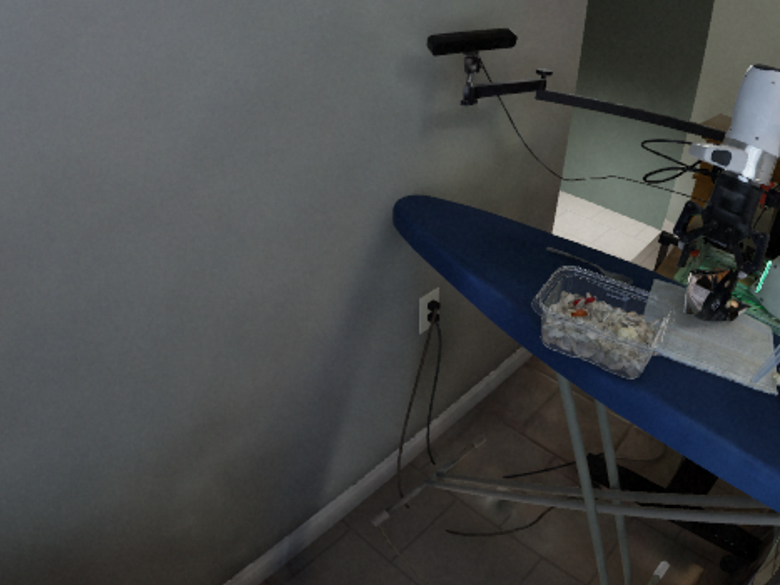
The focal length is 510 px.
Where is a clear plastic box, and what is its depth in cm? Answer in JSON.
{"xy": [605, 346], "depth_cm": 64.0}
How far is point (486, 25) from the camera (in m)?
1.009
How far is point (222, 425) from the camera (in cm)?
91.8
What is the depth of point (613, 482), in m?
1.041
